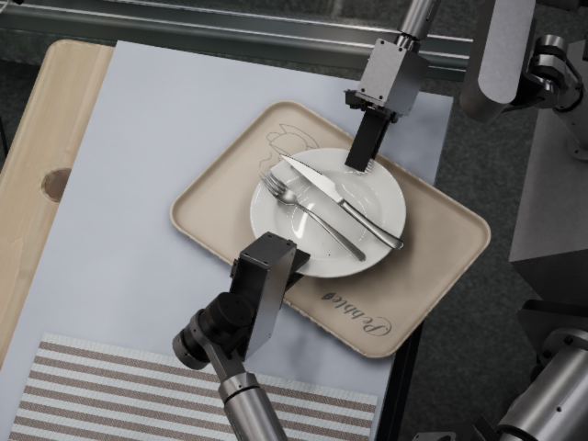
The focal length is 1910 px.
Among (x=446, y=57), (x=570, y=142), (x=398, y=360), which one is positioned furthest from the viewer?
(x=446, y=57)

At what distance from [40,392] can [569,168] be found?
0.825 m

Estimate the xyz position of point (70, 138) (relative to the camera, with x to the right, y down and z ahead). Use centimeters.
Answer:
(-31.9, -11.7, 272.1)

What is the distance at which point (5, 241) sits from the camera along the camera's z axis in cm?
262.9

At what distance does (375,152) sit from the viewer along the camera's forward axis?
2.608 m

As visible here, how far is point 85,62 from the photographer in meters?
2.794

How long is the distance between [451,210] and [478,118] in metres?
0.722

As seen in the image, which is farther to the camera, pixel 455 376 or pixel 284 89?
pixel 455 376

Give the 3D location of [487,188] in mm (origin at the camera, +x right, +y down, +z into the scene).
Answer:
(348, -57, 3426)

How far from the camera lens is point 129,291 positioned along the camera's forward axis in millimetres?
2553

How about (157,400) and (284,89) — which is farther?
(284,89)

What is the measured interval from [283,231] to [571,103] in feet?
2.321

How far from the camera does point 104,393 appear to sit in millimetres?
2468

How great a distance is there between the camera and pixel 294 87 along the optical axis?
2.731m

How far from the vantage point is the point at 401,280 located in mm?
2548

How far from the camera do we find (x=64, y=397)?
8.091 feet

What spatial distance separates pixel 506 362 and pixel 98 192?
2.986 feet
